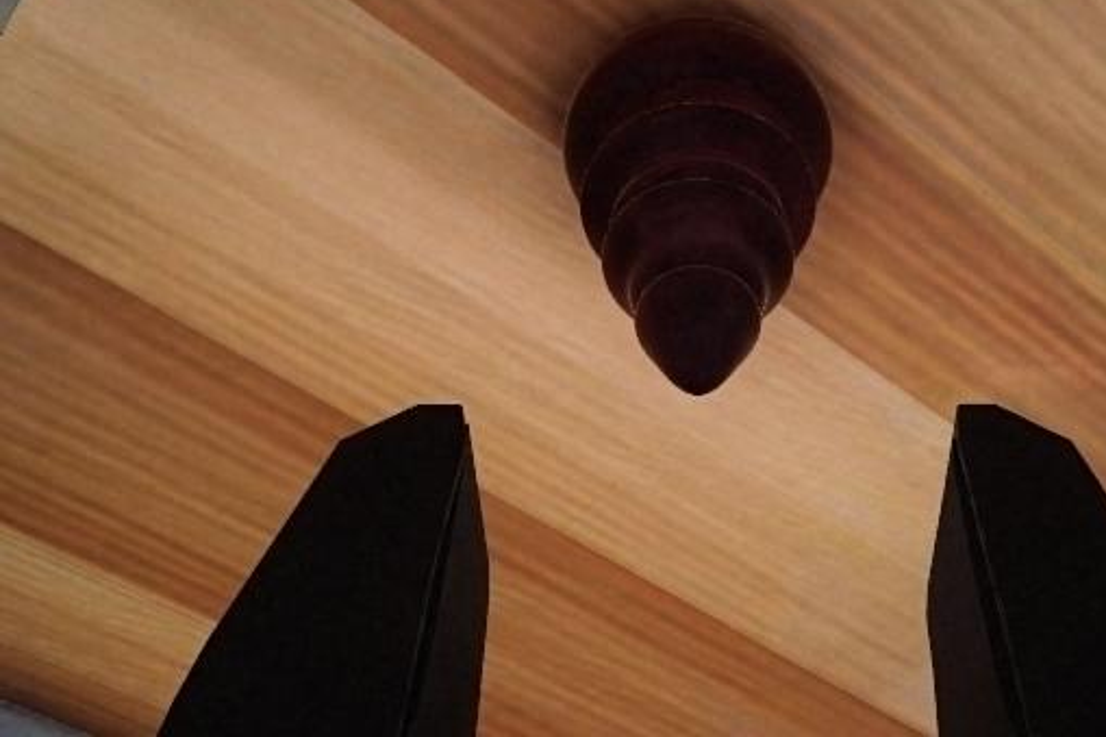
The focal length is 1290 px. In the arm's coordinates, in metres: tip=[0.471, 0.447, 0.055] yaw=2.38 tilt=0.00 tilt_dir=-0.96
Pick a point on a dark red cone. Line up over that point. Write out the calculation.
Dark red cone: pixel (679, 251)
Spot straight below the gripper: (706, 391)
Gap right in the image: about -0.003 m
Gap up in the image: about 0.010 m
Image right, in the arm's axes = (cos(yaw), sin(yaw)) = (cos(2.38), sin(2.38)) = (-0.724, 0.690)
Image up, in the arm's axes = (-sin(yaw), cos(yaw)) = (-0.690, -0.724)
Move = gap right * image right + gap up * image up = -0.003 * (-0.724, 0.690) + 0.010 * (-0.690, -0.724) = (-0.005, -0.009) m
New position = tip + move = (0.471, 0.447) + (-0.005, -0.009) = (0.466, 0.438) m
Length of the move = sqrt((-0.005)^2 + (-0.009)^2) = 0.010 m
Already lined up (within 0.02 m)? 0.010 < 0.02, so yes
